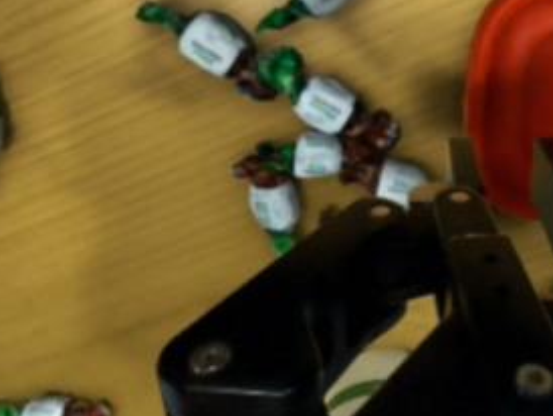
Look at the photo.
Operator: Depth to point (53, 202), please. Use centimeters. Answer in a sentence.
Robot: It's 29.1 cm away.
Operator: Could you work out the distance between the candy at pixel (210, 47) and point (356, 13) in centimeters? Answer in a sentence.
Robot: I'd say 5.9 cm.
Operator: Kindly provide the distance between point (307, 198) and point (426, 382). Use centimeters. Tell me briefly.
Robot: About 18.3 cm, straight-line.
